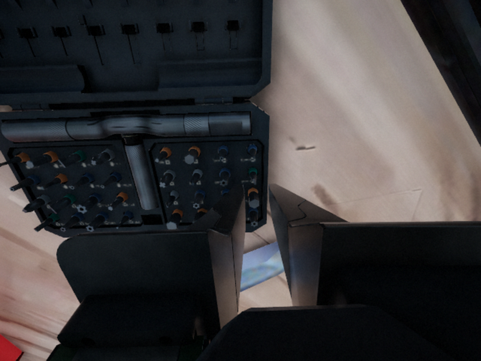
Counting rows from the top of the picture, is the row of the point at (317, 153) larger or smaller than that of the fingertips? smaller
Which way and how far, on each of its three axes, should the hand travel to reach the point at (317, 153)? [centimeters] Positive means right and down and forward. (+4.7, -1.2, +4.1)
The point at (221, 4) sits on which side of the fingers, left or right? left
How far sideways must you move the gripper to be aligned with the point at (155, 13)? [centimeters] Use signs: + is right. -5.1
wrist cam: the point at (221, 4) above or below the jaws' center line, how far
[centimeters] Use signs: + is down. -9.2
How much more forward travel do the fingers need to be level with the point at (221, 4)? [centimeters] 3.0
